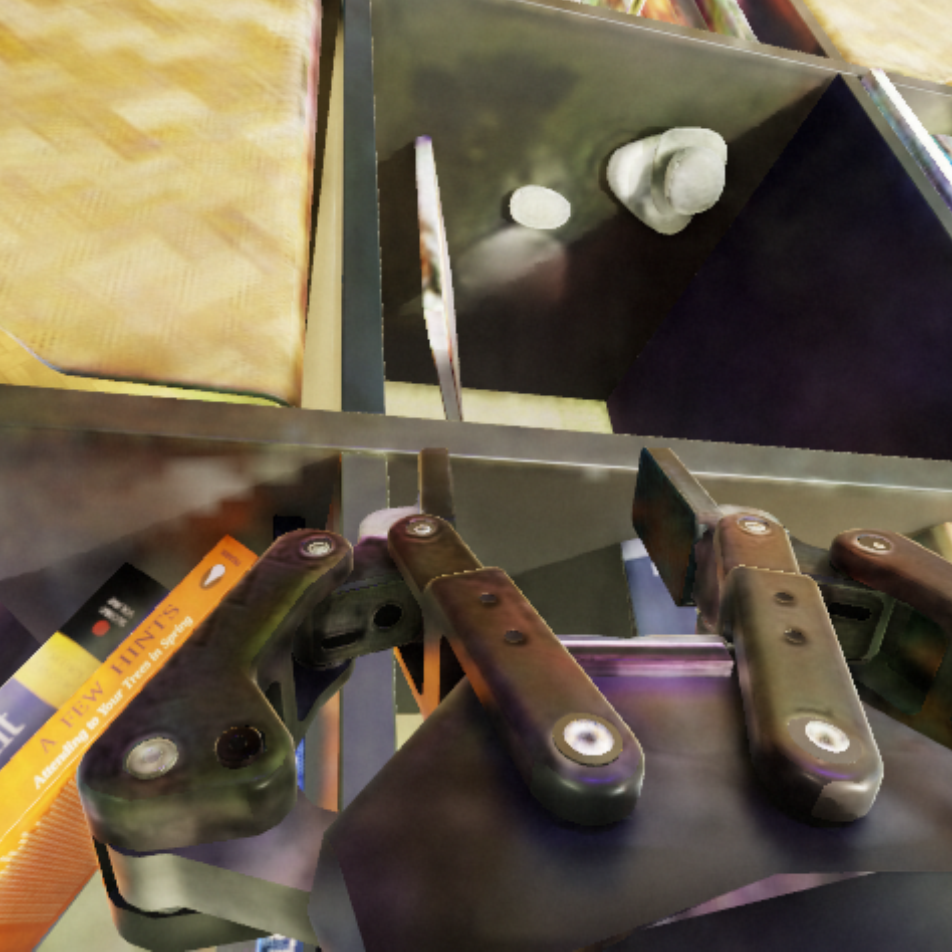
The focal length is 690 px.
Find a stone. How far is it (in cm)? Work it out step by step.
Location: (697, 175)
Edges: (694, 147), (694, 212)
Apparent span = 212 - 147 = 65 px
Real span: about 5.0 cm
Depth = focal length * real span / apparent span = 690 * 5.0 / 65 = 53.1 cm
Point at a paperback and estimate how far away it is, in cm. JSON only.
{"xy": [450, 368], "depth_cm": 46.3}
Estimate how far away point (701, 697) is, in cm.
8.9
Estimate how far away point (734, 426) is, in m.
0.576
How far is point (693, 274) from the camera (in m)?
0.646
